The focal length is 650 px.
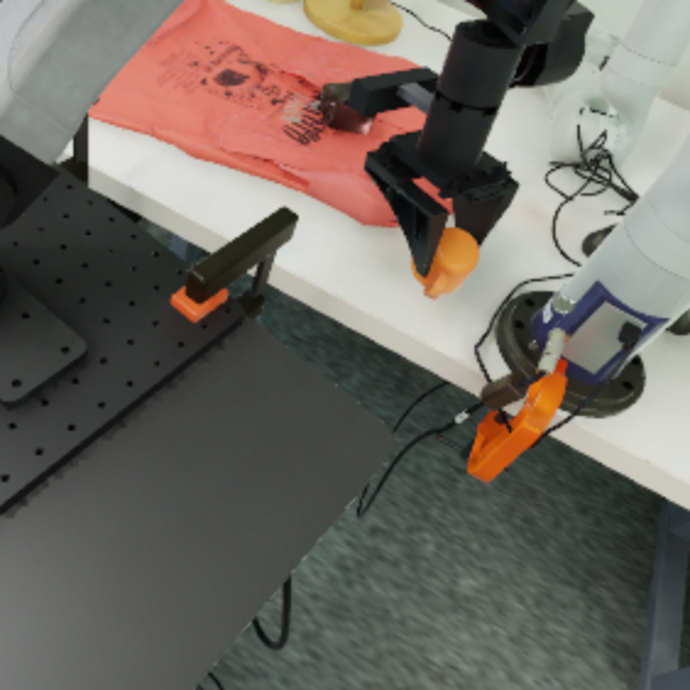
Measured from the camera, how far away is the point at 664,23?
0.84 meters

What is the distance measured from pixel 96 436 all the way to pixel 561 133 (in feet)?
2.53

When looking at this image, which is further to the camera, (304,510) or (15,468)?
(304,510)

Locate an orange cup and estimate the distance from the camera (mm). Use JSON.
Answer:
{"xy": [448, 277], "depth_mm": 646}

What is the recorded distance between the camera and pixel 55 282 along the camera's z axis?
45.1 centimetres

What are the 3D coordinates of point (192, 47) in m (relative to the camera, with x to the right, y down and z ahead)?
(-0.221, -0.405, 0.888)

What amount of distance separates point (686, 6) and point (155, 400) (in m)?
0.76

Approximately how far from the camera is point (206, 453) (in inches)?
16.56

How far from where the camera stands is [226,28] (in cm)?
94.1

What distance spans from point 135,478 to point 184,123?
0.53 m

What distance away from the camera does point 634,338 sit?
2.025 feet

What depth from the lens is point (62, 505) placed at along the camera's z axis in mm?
366

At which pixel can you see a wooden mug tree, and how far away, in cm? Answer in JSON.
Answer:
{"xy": [338, 18], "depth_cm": 103.2}

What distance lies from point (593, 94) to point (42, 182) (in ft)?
2.72

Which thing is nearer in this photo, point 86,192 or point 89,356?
point 89,356

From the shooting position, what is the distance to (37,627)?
1.054 feet

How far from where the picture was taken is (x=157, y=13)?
334 mm

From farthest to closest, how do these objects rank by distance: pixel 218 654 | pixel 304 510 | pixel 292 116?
pixel 292 116
pixel 304 510
pixel 218 654

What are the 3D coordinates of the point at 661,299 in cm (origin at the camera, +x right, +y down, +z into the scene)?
(25.5, -3.5, 61.0)
